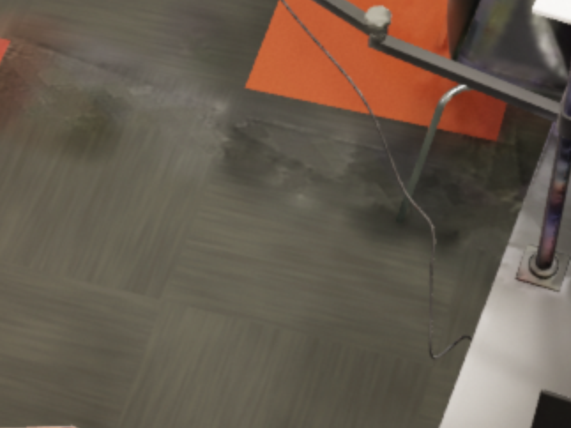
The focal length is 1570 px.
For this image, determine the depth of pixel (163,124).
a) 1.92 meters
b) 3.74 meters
b
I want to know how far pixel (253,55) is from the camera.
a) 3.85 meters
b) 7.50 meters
a
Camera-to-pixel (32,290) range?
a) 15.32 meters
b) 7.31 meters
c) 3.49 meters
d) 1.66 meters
c
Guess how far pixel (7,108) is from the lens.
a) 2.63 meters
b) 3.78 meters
b
